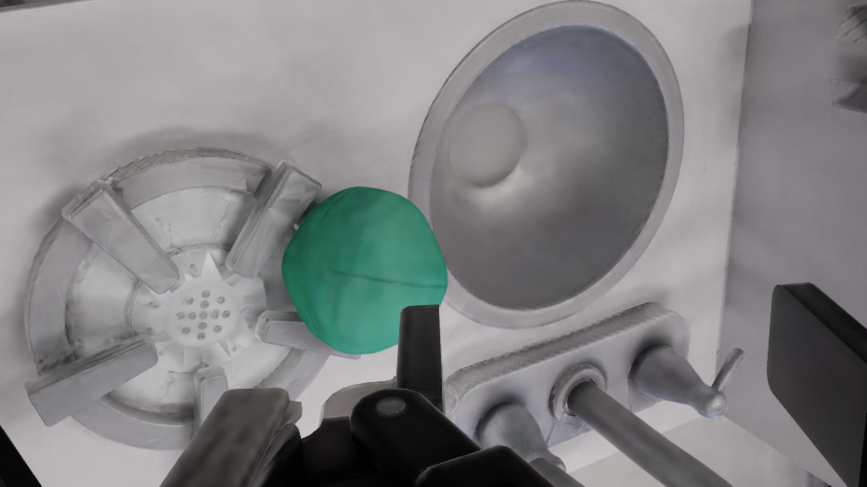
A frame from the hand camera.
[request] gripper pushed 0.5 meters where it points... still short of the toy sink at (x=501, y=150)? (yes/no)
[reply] no
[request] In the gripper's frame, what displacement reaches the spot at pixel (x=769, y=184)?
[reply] 0.154 meters right, 0.049 meters down, 0.297 meters forward
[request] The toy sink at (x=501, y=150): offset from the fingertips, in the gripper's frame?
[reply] 0.011 meters right, 0.036 meters down, 0.316 meters forward
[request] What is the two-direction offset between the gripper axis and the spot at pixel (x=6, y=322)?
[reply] 0.192 meters left, 0.063 meters down
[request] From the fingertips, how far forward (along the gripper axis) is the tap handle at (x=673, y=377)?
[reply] ~0.251 meters
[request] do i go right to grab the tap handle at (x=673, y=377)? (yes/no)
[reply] yes
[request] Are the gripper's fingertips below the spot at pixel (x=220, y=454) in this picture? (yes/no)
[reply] no
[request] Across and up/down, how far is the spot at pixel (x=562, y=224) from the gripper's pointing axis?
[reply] 0.047 meters right, 0.076 meters down
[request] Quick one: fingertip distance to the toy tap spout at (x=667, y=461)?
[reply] ~0.251 meters
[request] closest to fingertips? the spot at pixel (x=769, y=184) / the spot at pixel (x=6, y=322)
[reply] the spot at pixel (x=6, y=322)
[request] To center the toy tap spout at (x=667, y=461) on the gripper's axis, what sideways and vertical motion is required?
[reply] 0.081 meters right, 0.150 meters down
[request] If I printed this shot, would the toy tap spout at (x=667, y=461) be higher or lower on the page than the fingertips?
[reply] lower
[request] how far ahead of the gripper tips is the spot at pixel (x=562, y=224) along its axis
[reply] ~0.310 meters
